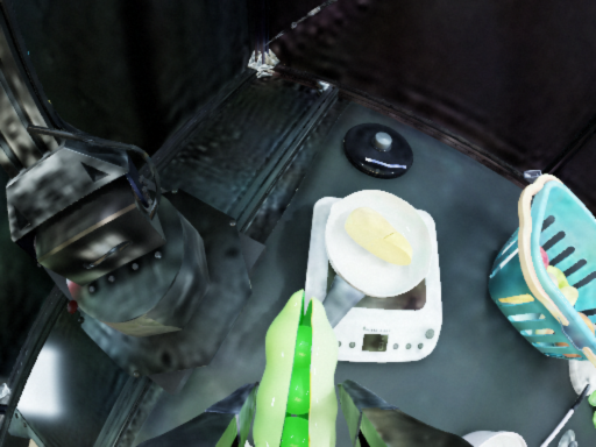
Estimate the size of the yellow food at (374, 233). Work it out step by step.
Physical size ≈ 7.7 cm
Edge pixels: (349, 214), (410, 260)
Size in pixels = sqrt((410 - 349)^2 + (260 - 214)^2) = 76 px
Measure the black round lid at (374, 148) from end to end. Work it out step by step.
Physical size ≈ 11.1 cm
Edge pixels: (345, 134), (410, 167)
Size in pixels = sqrt((410 - 345)^2 + (167 - 134)^2) = 73 px
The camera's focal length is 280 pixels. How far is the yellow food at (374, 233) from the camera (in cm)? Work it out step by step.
Distance = focal length * physical size / size in pixels = 280 * 7.7 / 76 = 28.4 cm
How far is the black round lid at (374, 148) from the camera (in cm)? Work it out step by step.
Distance = focal length * physical size / size in pixels = 280 * 11.1 / 73 = 42.6 cm
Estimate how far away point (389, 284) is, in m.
0.28
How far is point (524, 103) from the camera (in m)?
0.31
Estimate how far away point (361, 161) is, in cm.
38.5
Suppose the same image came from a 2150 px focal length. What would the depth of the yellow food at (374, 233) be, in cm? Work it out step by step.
Distance = focal length * physical size / size in pixels = 2150 * 7.7 / 76 = 217.8 cm
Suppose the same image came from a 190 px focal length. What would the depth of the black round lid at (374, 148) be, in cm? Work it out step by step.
Distance = focal length * physical size / size in pixels = 190 * 11.1 / 73 = 28.9 cm
